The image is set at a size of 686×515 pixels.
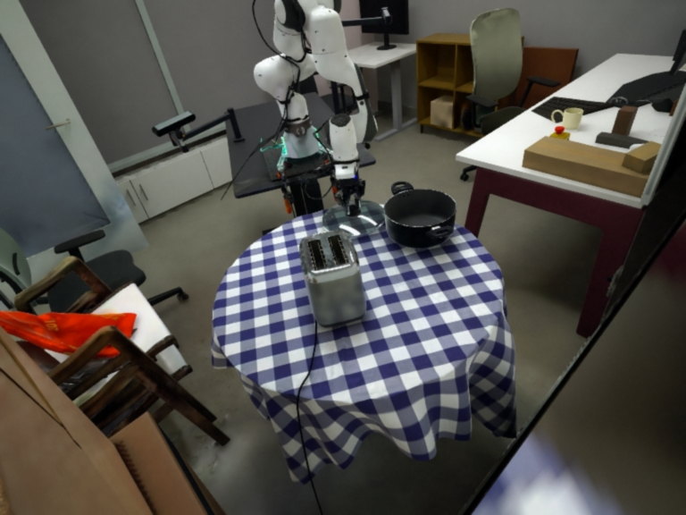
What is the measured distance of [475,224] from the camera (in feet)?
6.558

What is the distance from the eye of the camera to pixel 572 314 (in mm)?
1978

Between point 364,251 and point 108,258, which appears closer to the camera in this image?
point 364,251

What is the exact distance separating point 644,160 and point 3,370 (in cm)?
177.4

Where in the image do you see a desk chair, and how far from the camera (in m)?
(481, 64), 2.775 m

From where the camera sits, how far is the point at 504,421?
1206 millimetres

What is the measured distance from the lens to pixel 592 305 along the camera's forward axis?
173.1 centimetres

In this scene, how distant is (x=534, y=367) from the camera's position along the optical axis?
69.83 inches

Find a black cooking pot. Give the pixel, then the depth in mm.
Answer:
(414,218), 1486 mm

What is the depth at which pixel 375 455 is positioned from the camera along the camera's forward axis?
61.30 inches

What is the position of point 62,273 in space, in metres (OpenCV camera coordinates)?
(-1.037, 0.058, 1.458)

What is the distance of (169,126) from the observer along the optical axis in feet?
4.884

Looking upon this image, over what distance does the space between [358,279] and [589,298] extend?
1.242 metres

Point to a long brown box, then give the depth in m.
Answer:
(600, 164), 1.483 m

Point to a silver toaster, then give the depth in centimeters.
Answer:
(330, 259), 105.6 centimeters

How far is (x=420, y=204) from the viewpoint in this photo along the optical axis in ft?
4.860

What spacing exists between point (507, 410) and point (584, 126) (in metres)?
1.488

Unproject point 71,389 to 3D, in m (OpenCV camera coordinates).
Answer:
(-0.803, 0.389, 1.165)

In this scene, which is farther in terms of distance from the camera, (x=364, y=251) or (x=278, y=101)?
(x=278, y=101)

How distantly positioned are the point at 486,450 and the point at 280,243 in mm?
1118

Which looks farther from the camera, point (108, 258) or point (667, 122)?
point (108, 258)
